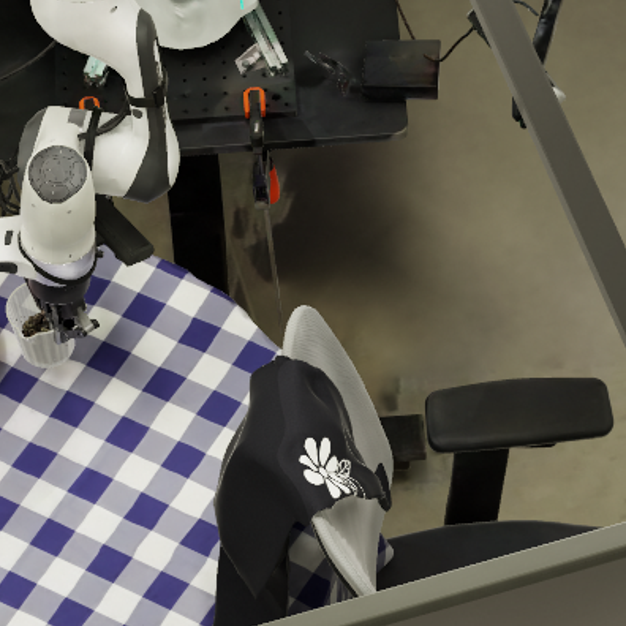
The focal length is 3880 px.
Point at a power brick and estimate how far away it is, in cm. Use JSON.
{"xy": [402, 73], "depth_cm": 490.8}
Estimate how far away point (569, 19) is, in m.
6.158
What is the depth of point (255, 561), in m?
4.403
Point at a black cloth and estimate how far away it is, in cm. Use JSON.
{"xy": [288, 395], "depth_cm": 437.9}
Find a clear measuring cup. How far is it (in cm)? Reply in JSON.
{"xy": [51, 356], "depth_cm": 478.7}
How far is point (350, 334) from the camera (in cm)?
581.4
